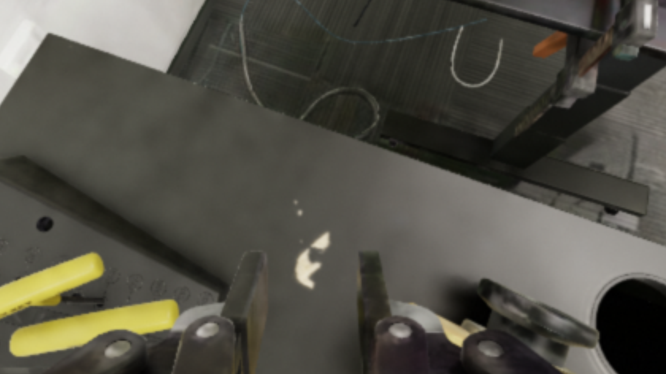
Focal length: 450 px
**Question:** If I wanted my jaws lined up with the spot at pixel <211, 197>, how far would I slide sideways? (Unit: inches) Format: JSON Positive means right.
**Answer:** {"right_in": -3.3}

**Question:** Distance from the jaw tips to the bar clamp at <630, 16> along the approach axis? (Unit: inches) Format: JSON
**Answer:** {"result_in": 8.0}

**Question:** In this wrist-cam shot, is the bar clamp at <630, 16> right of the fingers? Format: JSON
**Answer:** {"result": true}

